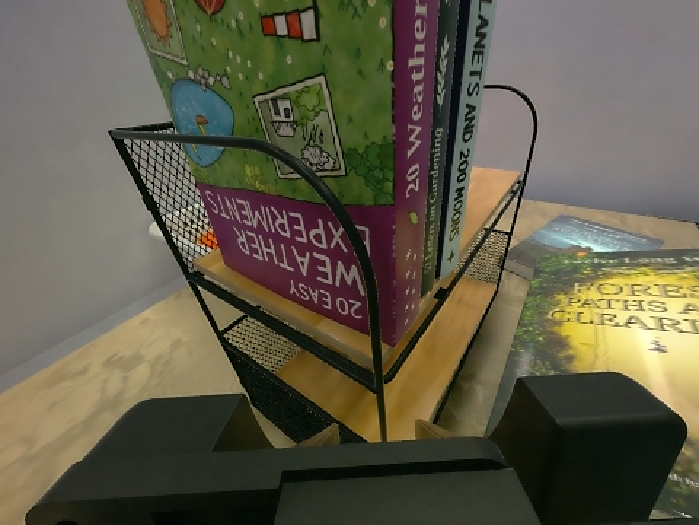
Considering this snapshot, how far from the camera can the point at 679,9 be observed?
1.399ft

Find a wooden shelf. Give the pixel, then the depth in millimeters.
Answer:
(373, 407), 255 millimeters

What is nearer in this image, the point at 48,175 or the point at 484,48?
the point at 484,48

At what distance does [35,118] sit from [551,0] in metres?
0.810

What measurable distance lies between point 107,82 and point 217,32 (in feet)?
1.268

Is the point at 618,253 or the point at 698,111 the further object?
the point at 698,111

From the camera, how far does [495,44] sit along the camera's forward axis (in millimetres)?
584

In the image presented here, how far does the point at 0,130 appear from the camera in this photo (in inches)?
12.11

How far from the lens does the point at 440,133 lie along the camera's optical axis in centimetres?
10.5

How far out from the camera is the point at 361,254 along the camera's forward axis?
0.081 meters

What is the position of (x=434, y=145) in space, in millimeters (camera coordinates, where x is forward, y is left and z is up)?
(104, -33, 44)

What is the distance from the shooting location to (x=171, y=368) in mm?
337

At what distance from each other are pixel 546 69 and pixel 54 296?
0.901 metres

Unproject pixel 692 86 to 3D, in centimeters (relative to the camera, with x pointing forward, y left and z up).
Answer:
(45.4, -60.4, 30.6)

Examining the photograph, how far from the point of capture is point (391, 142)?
0.251 feet

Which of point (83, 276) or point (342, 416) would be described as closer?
point (342, 416)

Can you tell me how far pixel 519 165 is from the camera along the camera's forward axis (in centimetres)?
66.5

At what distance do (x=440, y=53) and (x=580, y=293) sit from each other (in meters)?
0.211
